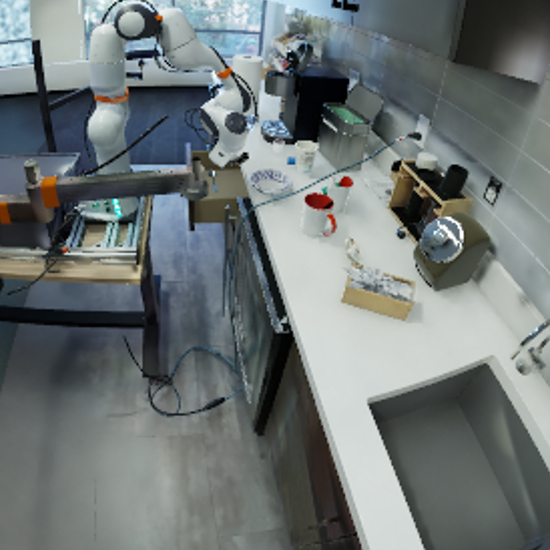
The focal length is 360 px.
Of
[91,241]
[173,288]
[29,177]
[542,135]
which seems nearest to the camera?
[29,177]

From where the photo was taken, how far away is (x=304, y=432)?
2.843ft

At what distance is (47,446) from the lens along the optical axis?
1.244 m

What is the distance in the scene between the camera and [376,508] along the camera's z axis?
0.563 meters

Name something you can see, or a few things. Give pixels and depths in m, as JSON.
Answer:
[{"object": "white mug", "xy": [314, 229], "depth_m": 1.063}, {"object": "black coffee machine", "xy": [310, 95], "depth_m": 1.381}, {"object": "appliance door", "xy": [265, 370], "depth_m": 1.054}]

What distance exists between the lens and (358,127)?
4.178ft

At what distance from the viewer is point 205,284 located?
2.064 meters

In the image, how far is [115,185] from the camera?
1.419 feet

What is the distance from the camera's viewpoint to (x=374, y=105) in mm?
1283

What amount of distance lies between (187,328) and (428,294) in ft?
4.090

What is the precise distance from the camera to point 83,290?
6.165 feet

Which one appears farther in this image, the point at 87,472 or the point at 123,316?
the point at 123,316

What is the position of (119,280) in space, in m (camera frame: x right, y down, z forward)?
(-0.470, 0.031, 1.042)

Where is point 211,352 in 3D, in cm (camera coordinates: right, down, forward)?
(-30.1, 38.8, 175.4)

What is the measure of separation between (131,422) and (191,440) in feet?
0.881

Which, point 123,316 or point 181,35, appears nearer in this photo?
point 181,35

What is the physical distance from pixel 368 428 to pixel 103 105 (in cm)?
109.4

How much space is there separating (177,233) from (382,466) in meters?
2.017
